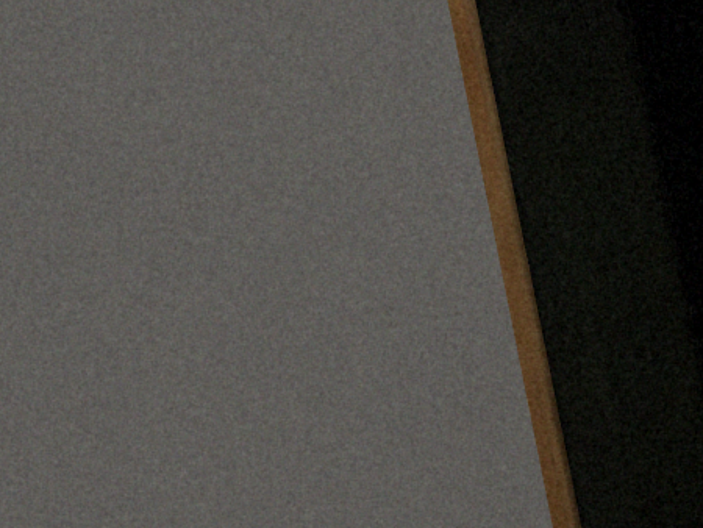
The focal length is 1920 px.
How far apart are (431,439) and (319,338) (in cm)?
7.0

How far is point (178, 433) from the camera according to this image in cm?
36.0

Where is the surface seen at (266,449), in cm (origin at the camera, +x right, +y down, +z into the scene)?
(-1.7, 3.8, 39.5)

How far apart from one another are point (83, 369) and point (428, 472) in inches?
6.68

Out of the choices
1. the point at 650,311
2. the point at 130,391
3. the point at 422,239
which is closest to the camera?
the point at 130,391

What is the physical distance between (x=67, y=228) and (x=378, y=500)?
0.141 metres

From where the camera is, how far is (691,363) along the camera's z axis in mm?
1877

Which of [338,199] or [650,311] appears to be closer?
[338,199]

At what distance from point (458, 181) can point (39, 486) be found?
0.850 ft

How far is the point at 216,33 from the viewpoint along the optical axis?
408mm

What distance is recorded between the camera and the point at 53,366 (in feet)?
1.054

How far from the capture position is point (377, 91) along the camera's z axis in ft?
1.634

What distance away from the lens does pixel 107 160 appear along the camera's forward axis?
35.2 cm

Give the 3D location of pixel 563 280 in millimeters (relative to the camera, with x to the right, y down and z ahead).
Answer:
(211, 16, 1919)

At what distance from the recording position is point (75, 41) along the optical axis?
1.143 feet

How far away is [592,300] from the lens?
1.909 m

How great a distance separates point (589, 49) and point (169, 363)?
157.9 cm

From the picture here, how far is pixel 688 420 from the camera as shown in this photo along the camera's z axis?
1881 mm

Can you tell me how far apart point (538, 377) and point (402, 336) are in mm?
184

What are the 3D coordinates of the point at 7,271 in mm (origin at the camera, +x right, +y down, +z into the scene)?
(-56, 1, 313)

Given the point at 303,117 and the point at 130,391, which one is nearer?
the point at 130,391

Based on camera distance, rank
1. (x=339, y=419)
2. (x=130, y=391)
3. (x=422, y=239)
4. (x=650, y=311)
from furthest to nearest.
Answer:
(x=650, y=311) → (x=422, y=239) → (x=339, y=419) → (x=130, y=391)
